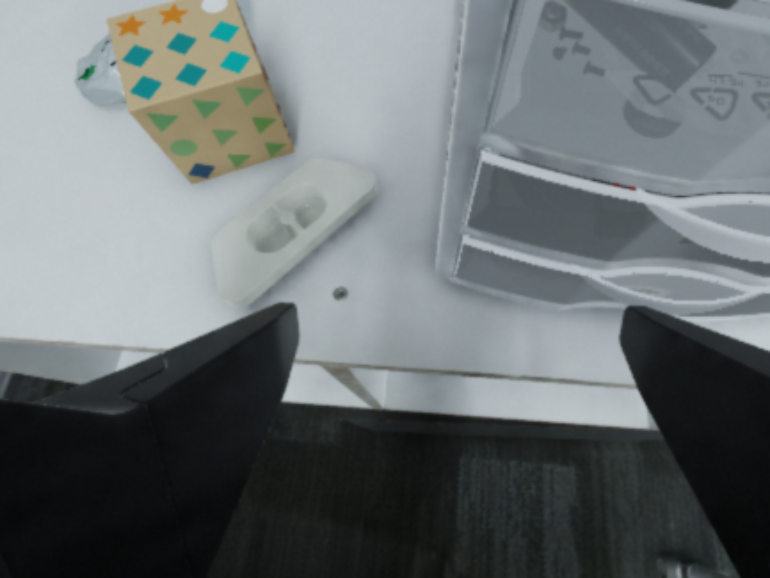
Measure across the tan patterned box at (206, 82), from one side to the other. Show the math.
Physical size ≈ 5.8 cm
Edge pixels: (128, 108), (262, 65)
Size in pixels = √((262 - 128)² + (108 - 65)²) = 141 px
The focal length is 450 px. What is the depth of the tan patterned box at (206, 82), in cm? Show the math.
Distance = focal length × physical size / size in pixels = 450 × 5.8 / 141 = 18.5 cm
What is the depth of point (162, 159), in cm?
24.7
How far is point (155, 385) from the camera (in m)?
0.064
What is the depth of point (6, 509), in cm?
4.1
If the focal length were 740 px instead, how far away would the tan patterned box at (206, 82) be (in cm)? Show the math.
Distance = focal length × physical size / size in pixels = 740 × 5.8 / 141 = 30.4 cm
